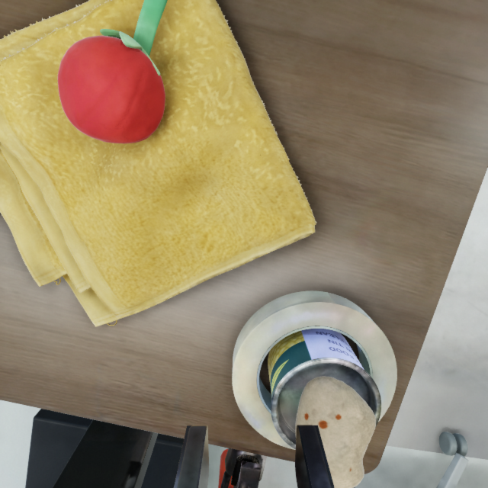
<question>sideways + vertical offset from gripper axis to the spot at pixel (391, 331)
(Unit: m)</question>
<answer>right: 0.106 m; down: 0.020 m</answer>
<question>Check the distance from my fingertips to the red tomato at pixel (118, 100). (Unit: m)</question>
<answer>0.159 m</answer>
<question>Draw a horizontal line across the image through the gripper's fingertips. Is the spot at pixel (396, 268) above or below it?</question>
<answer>above</answer>
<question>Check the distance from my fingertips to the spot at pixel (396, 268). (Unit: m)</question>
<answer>0.174 m</answer>
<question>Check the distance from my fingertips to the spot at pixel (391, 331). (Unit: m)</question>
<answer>0.172 m</answer>
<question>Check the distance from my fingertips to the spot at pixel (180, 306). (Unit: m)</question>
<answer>0.143 m</answer>
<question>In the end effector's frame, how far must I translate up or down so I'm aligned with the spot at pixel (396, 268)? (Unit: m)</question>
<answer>up: 0.028 m</answer>
